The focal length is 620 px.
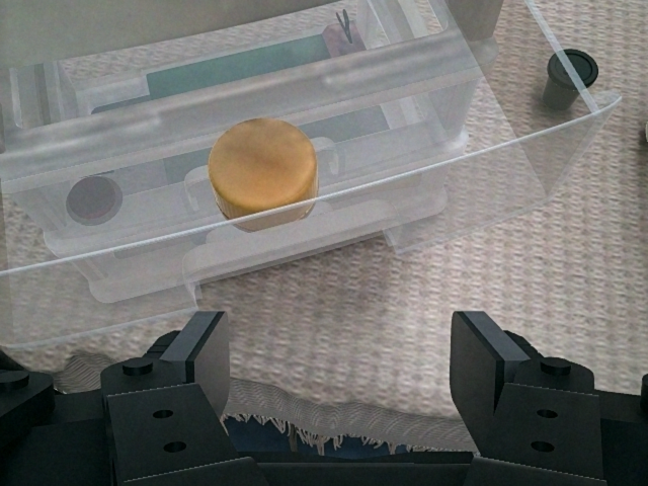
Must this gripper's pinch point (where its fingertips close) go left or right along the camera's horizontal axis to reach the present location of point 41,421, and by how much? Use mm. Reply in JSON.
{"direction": "left", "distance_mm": 48}

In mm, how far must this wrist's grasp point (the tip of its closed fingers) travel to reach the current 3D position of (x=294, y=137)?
96

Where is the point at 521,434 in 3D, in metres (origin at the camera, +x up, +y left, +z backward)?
(-0.022, -0.023, -0.071)

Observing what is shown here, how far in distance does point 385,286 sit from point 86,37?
0.217 meters

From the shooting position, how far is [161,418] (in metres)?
0.075

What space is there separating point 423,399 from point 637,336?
0.124m

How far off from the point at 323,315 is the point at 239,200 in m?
0.153

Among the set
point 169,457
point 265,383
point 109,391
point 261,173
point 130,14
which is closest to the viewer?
point 169,457

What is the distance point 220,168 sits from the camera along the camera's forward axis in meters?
0.212

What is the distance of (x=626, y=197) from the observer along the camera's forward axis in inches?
14.94

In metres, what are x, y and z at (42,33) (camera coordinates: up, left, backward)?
(0.061, 0.082, -0.180)

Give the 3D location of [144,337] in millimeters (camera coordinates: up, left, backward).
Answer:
(-52, 99, -342)

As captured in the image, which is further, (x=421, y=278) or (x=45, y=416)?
(x=421, y=278)

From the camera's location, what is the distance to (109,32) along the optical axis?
0.186 m

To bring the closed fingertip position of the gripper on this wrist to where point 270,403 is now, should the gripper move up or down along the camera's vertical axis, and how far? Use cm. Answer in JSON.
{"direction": "down", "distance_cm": 7.2}

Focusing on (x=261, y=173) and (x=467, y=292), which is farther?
(x=467, y=292)

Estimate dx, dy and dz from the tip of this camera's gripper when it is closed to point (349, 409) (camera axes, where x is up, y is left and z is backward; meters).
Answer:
(-0.067, -0.011, -0.204)

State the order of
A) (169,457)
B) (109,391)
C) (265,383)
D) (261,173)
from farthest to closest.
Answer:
(265,383) > (261,173) > (109,391) > (169,457)

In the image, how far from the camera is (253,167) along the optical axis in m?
0.212

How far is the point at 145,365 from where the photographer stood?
0.338 feet

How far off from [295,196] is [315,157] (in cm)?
1.7

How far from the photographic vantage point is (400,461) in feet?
0.259

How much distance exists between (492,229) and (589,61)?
0.122 m

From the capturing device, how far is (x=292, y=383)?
1.090ft

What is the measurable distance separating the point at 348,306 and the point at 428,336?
4.7 centimetres

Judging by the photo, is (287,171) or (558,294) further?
(558,294)

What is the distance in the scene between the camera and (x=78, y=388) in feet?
1.231
